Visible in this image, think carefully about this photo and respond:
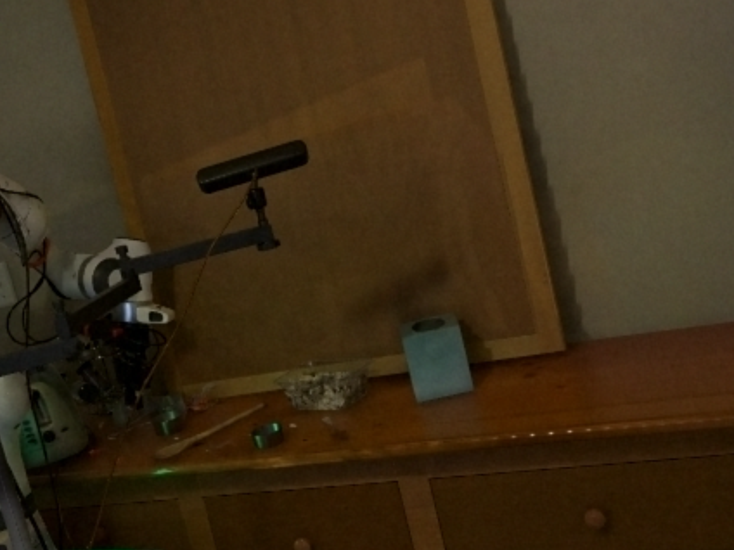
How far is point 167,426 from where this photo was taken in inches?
86.62

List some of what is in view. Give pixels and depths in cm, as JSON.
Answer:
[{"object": "cabinet drawer", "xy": [374, 509], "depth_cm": 197.3}]

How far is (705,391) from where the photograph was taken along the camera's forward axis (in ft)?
5.903

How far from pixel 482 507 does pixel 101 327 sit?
2.742 ft

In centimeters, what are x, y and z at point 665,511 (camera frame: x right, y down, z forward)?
(48.8, 39.0, 181.9)

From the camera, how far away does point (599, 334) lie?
2.236m

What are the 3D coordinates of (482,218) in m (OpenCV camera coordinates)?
(0.222, -0.110, 2.128)

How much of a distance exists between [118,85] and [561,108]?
0.950 meters

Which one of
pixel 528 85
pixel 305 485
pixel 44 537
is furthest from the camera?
pixel 528 85

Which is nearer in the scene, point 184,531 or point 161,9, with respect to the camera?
point 184,531

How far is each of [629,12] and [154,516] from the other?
1.337 meters

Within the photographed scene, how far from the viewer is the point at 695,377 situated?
6.144 ft

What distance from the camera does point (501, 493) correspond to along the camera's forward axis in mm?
1894

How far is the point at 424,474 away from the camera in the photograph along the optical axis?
192.6cm

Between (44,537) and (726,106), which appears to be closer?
(44,537)

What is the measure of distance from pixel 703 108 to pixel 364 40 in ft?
2.129

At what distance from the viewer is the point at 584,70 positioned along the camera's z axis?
6.910 feet

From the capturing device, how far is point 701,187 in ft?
6.908
